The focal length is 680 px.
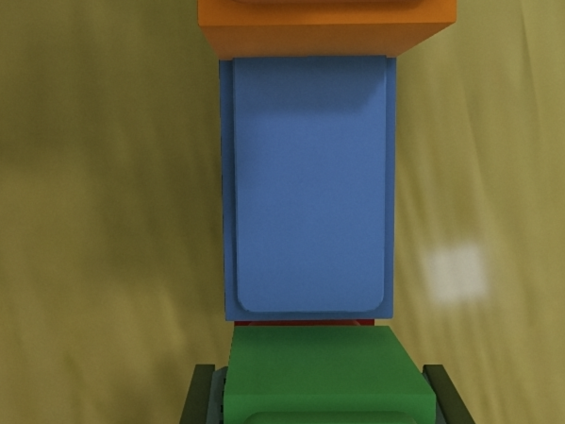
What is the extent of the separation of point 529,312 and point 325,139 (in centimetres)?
14.1

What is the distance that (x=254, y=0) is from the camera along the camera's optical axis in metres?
0.082

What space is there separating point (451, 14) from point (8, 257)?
0.181 metres

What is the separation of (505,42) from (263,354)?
14.7 cm

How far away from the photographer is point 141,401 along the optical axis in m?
0.229

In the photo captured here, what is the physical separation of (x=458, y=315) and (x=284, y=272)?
124mm

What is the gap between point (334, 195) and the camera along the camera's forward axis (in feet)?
0.398

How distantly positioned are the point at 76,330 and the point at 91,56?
9.0cm

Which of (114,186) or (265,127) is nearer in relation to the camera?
(265,127)

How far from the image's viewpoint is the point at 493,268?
0.228m

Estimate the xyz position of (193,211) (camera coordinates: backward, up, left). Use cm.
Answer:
(-22.2, 0.0, 2.9)

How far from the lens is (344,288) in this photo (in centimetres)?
12.3

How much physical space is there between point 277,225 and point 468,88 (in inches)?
4.86

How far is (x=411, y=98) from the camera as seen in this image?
22.1cm

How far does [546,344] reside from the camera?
0.758ft

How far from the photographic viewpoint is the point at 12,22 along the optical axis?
214 millimetres

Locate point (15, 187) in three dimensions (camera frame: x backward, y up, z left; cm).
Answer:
(-22.0, 0.8, 8.7)

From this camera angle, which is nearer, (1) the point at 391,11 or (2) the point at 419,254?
(1) the point at 391,11

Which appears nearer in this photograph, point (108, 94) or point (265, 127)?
point (265, 127)

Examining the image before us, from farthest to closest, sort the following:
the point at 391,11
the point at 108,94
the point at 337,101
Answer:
the point at 108,94 → the point at 337,101 → the point at 391,11

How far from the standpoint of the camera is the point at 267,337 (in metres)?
0.130

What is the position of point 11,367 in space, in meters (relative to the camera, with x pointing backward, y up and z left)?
(-0.227, -0.053, 0.092)

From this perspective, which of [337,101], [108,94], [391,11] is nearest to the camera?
[391,11]
